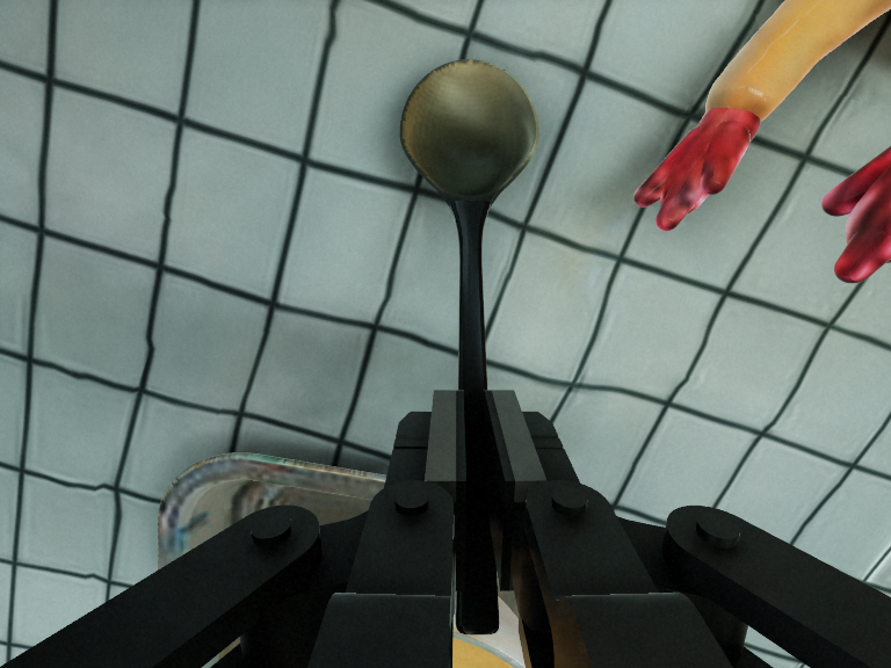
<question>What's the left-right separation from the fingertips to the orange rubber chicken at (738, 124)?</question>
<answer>2.5 in to the right</answer>
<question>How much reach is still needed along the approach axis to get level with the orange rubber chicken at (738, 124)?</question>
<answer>1.3 in</answer>
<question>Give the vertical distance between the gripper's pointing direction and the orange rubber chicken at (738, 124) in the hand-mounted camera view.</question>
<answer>2.7 in up</answer>
